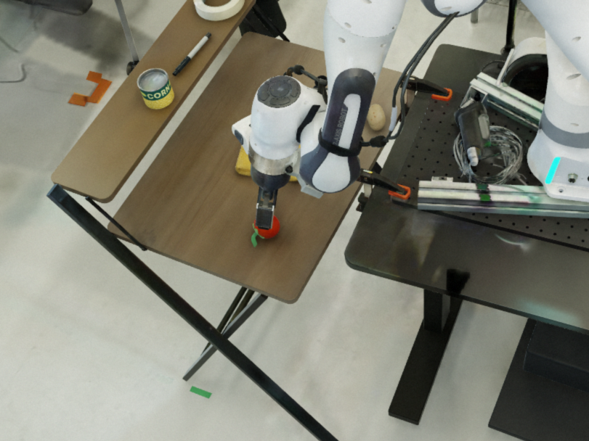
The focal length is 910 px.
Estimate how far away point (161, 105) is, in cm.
189.5
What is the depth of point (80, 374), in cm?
252.4
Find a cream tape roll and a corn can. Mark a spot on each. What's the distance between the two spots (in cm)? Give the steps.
Cream tape roll: pixel (218, 15), depth ≈ 201.8 cm
Corn can: pixel (155, 79), depth ≈ 188.6 cm
Gap in the image plane ≈ 20.6 cm
Depth gap = 201.8 - 188.6 = 13.2 cm
Total distance = sqrt(gap in the image plane^2 + depth gap^2) = sqrt(20.6^2 + 13.2^2) = 24.5 cm
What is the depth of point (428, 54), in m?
3.042
